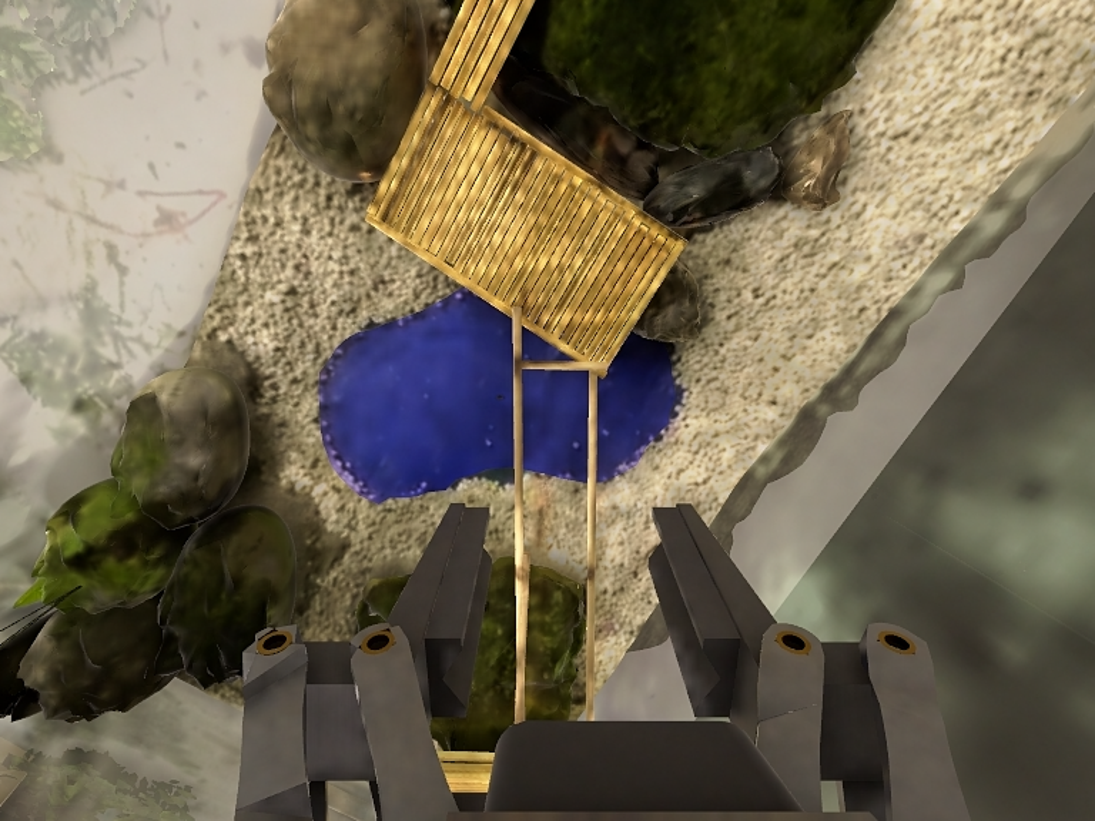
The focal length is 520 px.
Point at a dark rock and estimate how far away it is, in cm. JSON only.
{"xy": [64, 669], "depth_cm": 18.3}
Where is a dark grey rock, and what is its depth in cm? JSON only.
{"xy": [739, 170], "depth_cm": 18.3}
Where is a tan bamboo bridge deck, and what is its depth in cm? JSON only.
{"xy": [511, 210], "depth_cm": 17.4}
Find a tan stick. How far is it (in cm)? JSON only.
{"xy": [521, 622], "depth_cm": 19.7}
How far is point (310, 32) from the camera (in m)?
0.146
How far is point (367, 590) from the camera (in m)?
0.229
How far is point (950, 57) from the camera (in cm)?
17.4
